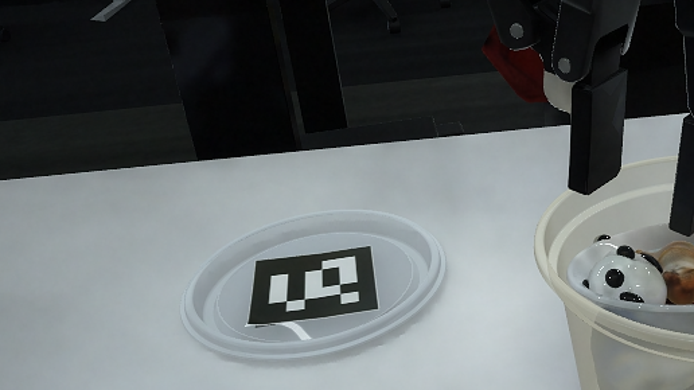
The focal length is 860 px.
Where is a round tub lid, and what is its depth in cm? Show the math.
Location: (284, 268)
Edge pixels: (180, 311), (446, 258)
Size in the image = sqrt((446 - 180)^2 + (311 - 258)^2) = 271 px
Physical size: about 11.8 cm
Depth = focal length * physical size / size in the image = 860 * 11.8 / 271 = 37.4 cm
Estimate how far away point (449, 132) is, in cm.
185.0
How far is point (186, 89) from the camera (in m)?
0.75
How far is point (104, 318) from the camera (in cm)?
39.4
